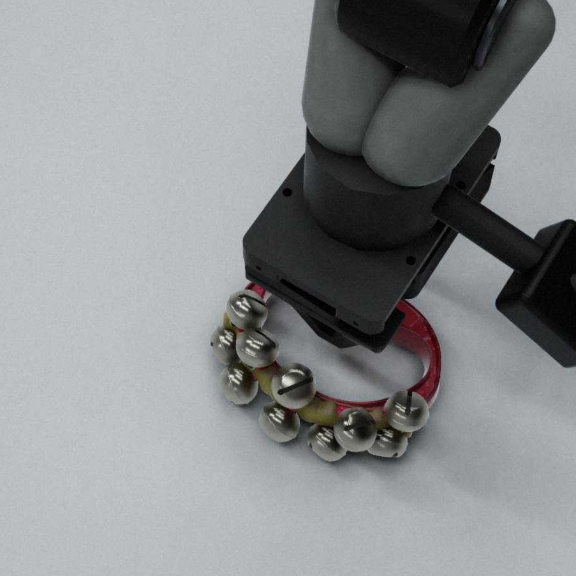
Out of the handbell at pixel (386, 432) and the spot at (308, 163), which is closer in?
the spot at (308, 163)

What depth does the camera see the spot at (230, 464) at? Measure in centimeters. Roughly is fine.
59 centimetres

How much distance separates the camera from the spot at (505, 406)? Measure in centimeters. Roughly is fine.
61 centimetres

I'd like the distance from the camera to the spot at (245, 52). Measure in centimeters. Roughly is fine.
69 centimetres

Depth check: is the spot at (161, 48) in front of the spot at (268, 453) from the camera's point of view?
no

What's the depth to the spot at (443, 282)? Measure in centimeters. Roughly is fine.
64 centimetres

